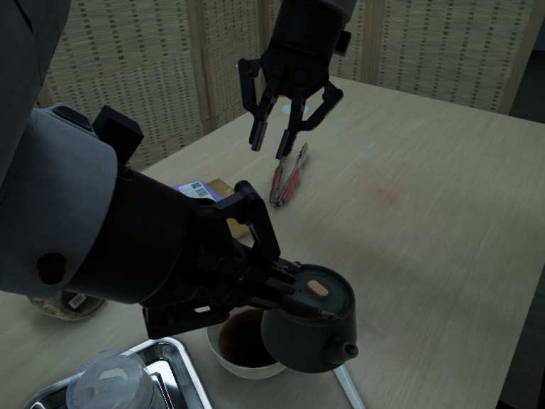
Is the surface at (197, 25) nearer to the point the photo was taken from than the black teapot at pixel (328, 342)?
Nope
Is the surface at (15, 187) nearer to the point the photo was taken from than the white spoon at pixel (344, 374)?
Yep
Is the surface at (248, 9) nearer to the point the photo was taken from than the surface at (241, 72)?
Nope
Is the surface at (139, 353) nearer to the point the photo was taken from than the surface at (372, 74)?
Yep
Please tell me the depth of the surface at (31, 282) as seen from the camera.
About 17.4 centimetres
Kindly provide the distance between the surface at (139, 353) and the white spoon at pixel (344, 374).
About 25.1 centimetres
